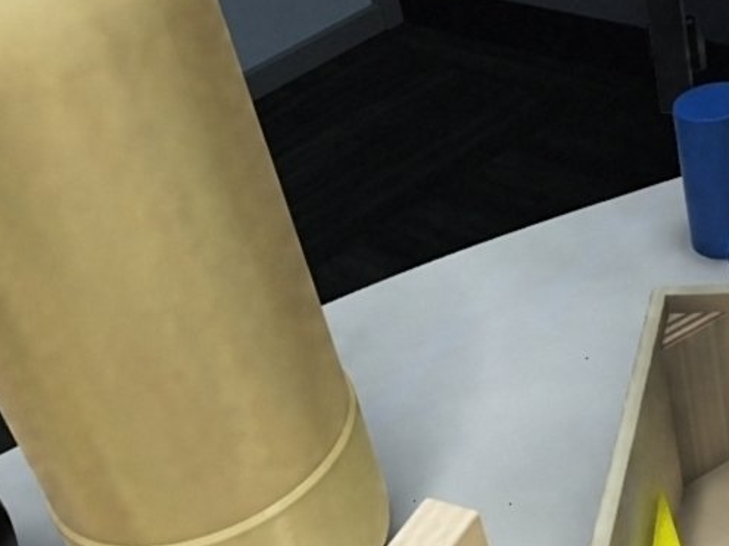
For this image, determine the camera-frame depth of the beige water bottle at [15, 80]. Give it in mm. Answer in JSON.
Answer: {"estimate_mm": 276}
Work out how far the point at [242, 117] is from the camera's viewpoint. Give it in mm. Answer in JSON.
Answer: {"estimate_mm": 320}
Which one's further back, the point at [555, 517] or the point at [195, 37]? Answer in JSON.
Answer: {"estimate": "point at [555, 517]"}
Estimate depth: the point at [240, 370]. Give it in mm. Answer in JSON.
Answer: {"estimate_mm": 327}
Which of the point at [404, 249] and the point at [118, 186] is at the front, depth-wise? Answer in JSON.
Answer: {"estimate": "point at [118, 186]"}
